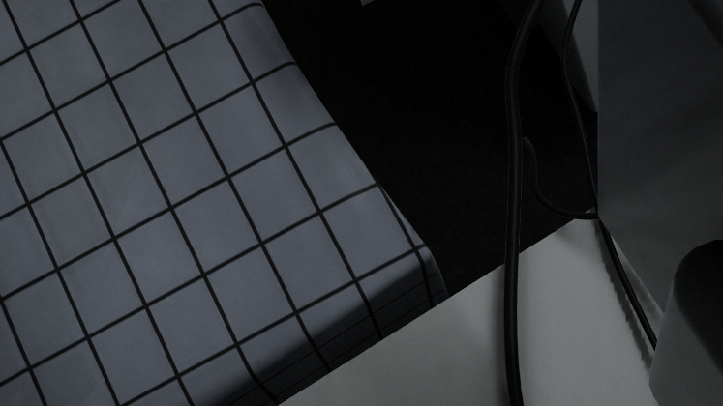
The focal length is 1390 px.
How far would I have to move to get from the spot at 216,65 to the spot at 282,56 in a straight line (cm)? Digits only. Answer: 4.2
How long would a straight line from the spot at 165,219 to the spot at 39,17 be (cm)? Digits only. Answer: 16.4
How far off is the spot at 189,365 from whoever took this picture (cm)? Digits only. Answer: 81.3
How far away does the spot at 39,17 sit from the point where this was shot (cm)? Digits only. Answer: 89.0
Estimate depth: the spot at 173,222. Measure in cm. Digits only. Answer: 83.9
How far away does the spot at 53,93 sit from the point where this was shot (cm)? Digits only. Answer: 87.4
How far is the spot at 165,219 from me, looking through this camera (cm)? Digits only. Answer: 84.0
What depth would a depth sensor at the camera report for the spot at 216,65 (cm)? Digits only. Answer: 86.2
